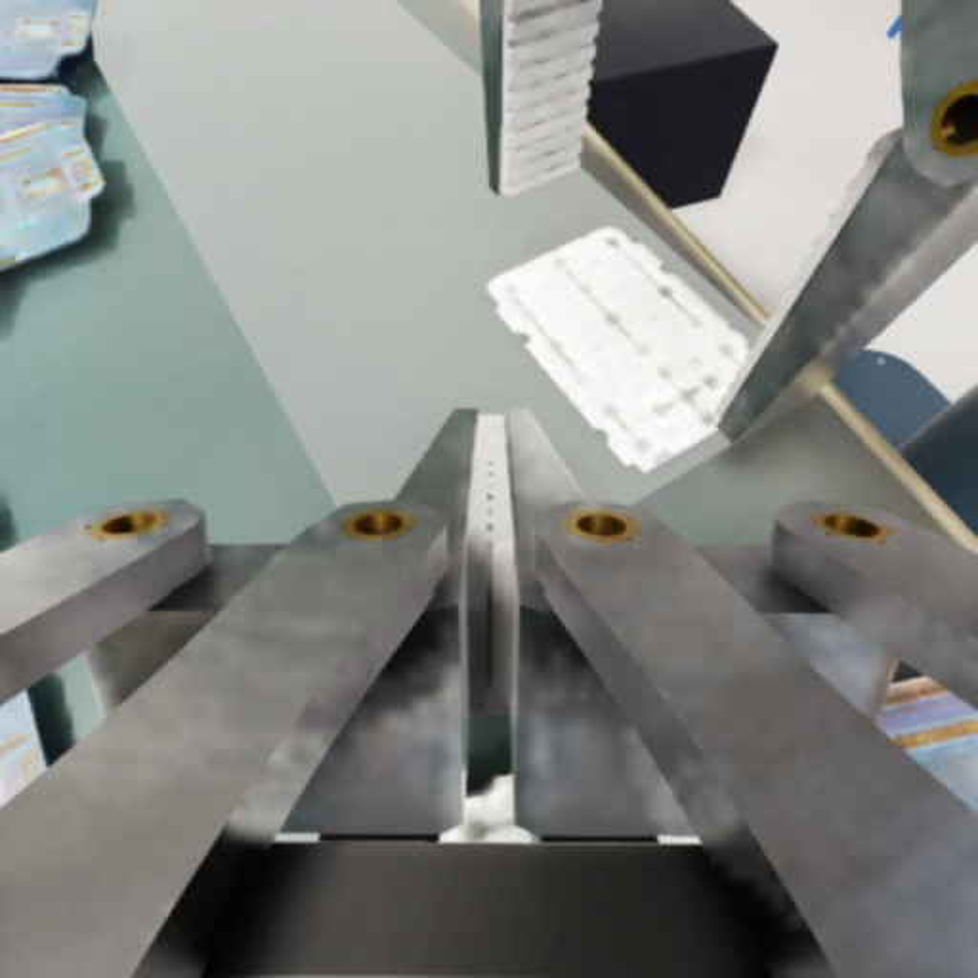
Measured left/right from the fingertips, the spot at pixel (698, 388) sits five centimetres to the right.
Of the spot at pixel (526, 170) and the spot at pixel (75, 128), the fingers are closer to the spot at pixel (526, 170).
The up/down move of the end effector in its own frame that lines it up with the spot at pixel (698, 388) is one centimetre up.
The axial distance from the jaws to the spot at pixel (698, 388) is three centimetres.
